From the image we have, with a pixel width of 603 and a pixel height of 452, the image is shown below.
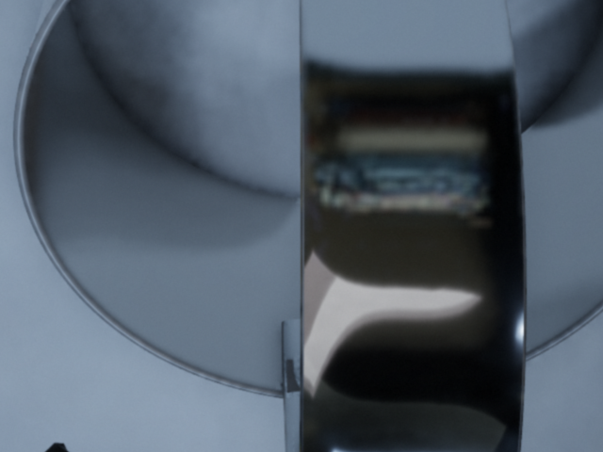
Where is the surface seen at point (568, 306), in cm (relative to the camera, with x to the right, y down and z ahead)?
(2.8, 0.8, 14.4)

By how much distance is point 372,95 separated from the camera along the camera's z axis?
91 millimetres

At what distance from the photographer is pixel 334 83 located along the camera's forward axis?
3.58 inches

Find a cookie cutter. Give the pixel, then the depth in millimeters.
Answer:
[458, 246], 88 millimeters

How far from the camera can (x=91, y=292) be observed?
0.14 m

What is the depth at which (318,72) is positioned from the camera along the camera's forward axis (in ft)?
0.30

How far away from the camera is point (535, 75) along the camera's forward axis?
16.4cm

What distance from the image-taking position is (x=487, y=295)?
0.289 feet

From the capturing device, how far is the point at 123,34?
15.9 cm

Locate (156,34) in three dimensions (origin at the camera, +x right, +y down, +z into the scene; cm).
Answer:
(-1.7, -2.3, 15.9)

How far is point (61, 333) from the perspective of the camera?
190 mm
